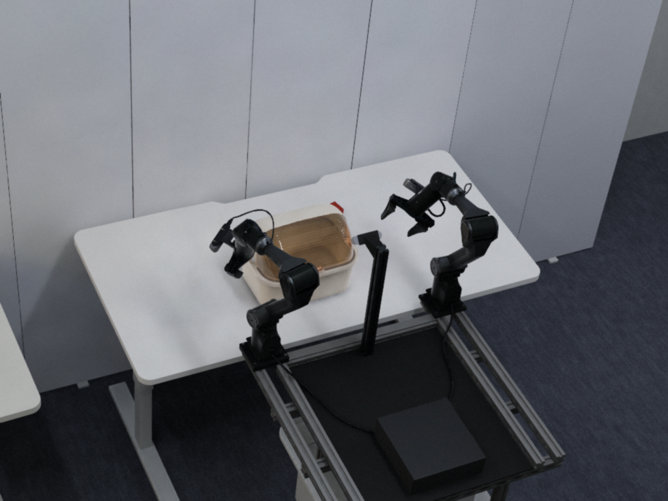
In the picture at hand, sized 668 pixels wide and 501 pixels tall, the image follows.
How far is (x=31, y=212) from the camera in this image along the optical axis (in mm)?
4513

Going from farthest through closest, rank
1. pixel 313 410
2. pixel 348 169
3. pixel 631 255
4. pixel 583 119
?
pixel 631 255
pixel 583 119
pixel 348 169
pixel 313 410

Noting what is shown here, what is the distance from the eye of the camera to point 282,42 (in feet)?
14.799

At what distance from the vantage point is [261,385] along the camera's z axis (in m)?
4.149

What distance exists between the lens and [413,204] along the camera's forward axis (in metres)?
4.349

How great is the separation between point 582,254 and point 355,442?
2176 millimetres

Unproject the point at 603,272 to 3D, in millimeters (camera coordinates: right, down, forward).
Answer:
(1110, 90, 5847)

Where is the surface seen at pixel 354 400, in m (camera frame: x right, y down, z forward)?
(0.060, 0.440, 4.157)

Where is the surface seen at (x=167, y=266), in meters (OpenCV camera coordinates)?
(-0.532, 0.051, 4.556)

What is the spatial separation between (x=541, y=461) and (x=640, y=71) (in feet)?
6.269

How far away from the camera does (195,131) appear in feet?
15.018

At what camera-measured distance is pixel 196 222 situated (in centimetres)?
472.3

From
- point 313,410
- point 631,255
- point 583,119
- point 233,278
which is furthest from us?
point 631,255

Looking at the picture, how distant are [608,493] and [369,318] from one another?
1.350 metres

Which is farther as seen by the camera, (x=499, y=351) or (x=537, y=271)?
(x=499, y=351)

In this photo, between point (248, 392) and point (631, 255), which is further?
point (631, 255)

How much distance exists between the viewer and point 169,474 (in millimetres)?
4882

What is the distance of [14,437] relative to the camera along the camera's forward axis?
4940 millimetres

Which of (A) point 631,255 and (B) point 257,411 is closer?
(B) point 257,411

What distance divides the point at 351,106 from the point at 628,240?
1.745 m

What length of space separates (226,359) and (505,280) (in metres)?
0.990

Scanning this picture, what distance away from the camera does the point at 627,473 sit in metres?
5.066

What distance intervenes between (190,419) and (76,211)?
93.1 cm
